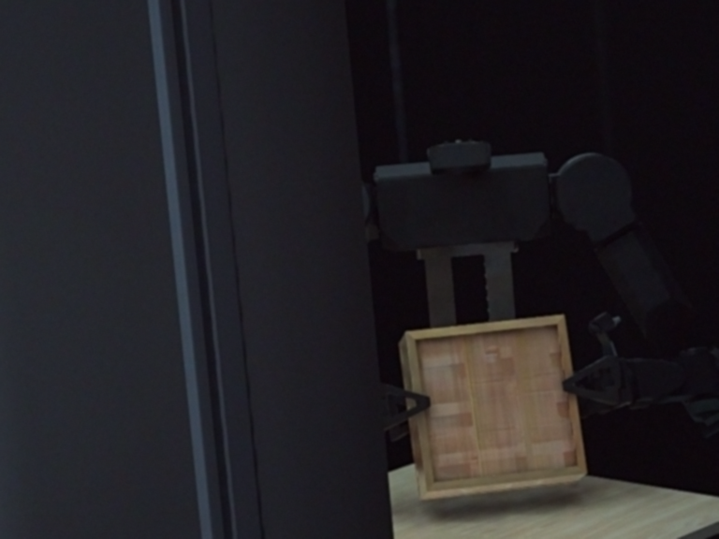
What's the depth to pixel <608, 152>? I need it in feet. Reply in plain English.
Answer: It's roughly 16.8ft from the lens.
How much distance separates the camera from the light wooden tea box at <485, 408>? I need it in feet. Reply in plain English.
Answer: Roughly 12.8ft from the viewpoint.
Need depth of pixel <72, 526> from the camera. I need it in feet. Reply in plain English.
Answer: Somewhere near 7.5ft.
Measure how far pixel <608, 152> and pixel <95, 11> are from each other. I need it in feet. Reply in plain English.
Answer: About 9.8ft apart.
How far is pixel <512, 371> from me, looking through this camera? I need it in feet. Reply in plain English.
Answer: Roughly 12.9ft from the viewpoint.
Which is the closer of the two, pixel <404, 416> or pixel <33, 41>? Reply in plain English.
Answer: pixel <33, 41>
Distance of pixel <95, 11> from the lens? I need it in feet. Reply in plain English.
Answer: Roughly 7.3ft from the viewpoint.
